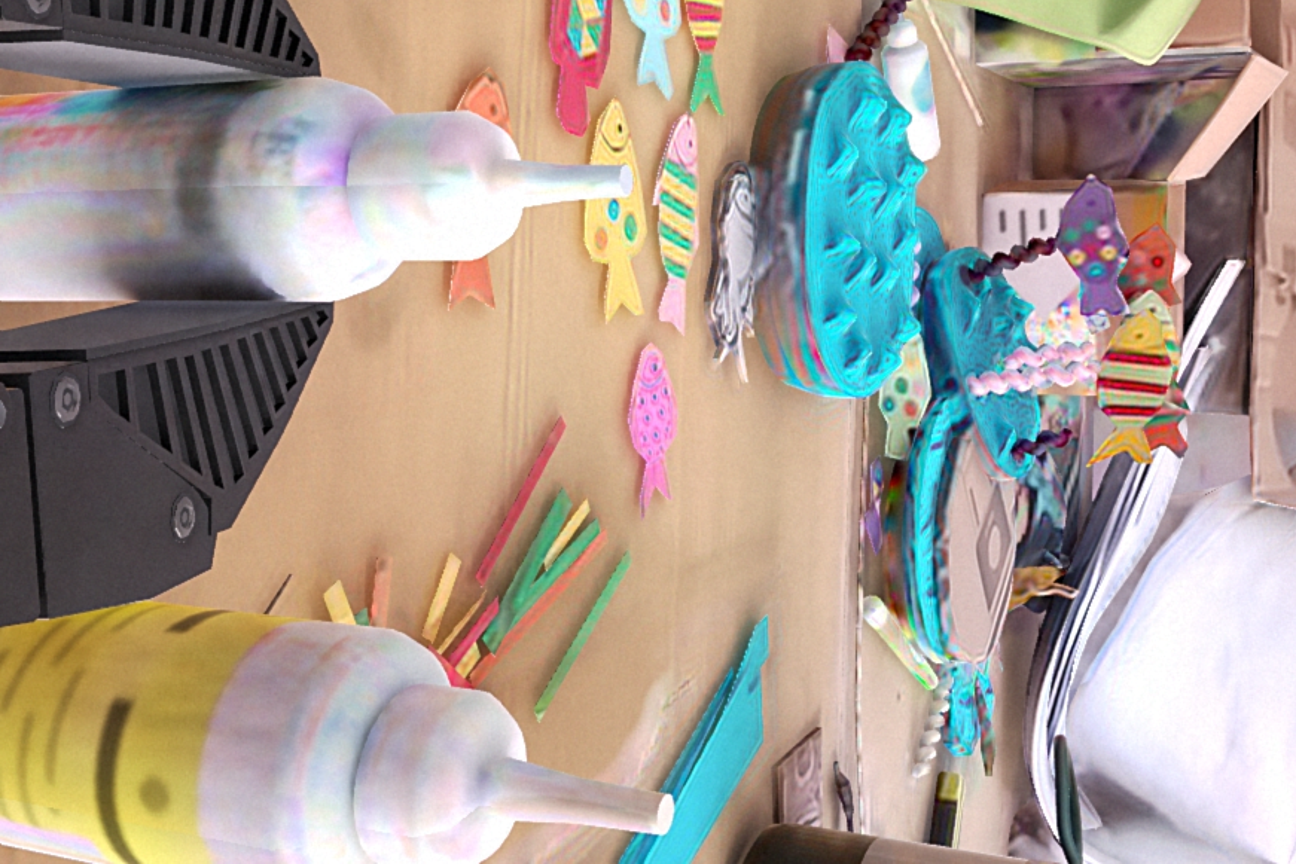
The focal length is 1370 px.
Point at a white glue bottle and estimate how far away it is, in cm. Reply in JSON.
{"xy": [130, 153], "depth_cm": 18.2}
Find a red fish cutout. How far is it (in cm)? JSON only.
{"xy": [581, 67], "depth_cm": 41.6}
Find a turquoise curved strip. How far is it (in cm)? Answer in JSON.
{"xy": [918, 484], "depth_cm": 69.3}
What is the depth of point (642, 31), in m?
0.461
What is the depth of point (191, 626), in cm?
20.3
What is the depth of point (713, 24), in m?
0.509
